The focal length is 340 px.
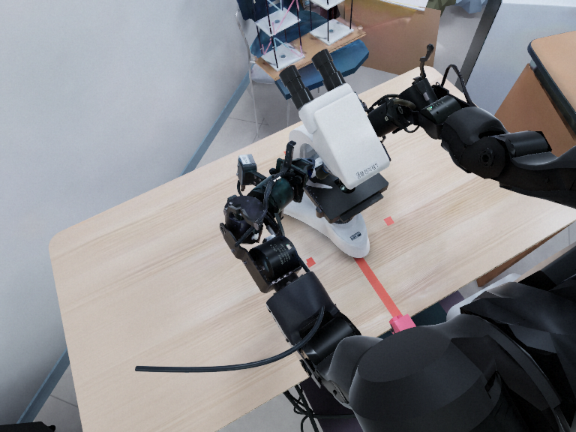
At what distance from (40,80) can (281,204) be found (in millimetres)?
929

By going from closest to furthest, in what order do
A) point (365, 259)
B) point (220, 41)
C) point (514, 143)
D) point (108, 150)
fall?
point (514, 143)
point (365, 259)
point (108, 150)
point (220, 41)

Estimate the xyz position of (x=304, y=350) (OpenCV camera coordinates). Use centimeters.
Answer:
(2.1, 16.7, 42.1)

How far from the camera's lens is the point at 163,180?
5.493 feet

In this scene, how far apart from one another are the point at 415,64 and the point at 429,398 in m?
2.192

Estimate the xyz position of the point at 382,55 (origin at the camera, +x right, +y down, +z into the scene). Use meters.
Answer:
(0.574, -0.977, 2.075)

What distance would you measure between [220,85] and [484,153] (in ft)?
5.532

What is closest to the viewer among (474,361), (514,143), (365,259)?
(474,361)

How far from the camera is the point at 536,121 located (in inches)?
42.71

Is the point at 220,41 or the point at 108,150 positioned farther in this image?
the point at 220,41

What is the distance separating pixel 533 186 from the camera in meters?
0.409

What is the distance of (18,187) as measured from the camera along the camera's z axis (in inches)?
40.64

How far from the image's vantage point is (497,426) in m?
0.191

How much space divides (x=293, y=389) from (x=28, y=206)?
3.733ft

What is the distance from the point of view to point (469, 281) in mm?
740

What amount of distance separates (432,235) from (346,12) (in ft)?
5.850

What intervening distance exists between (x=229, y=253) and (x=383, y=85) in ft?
2.255

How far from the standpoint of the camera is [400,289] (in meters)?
0.744

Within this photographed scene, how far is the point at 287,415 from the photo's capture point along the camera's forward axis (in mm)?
1301

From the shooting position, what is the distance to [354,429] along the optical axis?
32.20 inches

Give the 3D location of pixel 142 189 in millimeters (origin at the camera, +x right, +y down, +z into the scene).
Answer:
(-664, -122, 1557)

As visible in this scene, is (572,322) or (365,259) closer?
(572,322)

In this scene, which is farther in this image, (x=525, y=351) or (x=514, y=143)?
(x=514, y=143)
